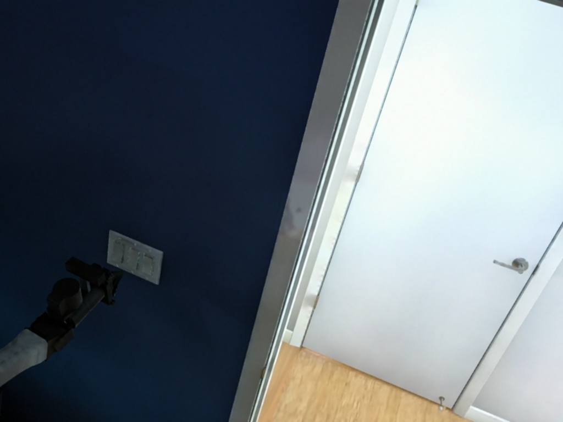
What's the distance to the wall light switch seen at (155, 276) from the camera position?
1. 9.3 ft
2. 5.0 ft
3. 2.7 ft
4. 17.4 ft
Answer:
2. 5.0 ft
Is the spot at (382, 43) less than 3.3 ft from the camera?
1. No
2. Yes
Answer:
1. No
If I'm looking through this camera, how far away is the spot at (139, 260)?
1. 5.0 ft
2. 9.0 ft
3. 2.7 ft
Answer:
1. 5.0 ft
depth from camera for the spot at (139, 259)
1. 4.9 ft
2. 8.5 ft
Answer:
1. 4.9 ft
